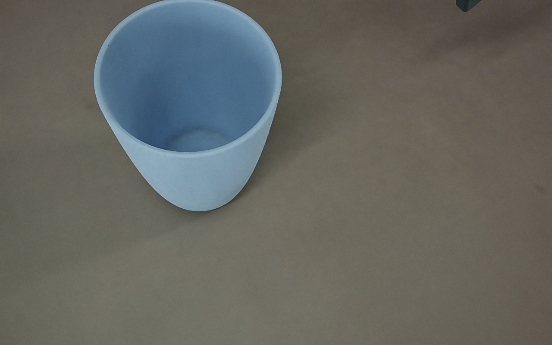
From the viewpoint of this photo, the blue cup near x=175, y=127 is 334 millimetres away.
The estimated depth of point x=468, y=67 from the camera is 384 millimetres.
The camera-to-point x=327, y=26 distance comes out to 386 millimetres.
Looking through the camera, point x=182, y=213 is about 328 millimetres away.
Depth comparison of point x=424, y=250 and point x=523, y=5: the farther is point x=523, y=5.
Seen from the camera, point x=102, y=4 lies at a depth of 377 millimetres.
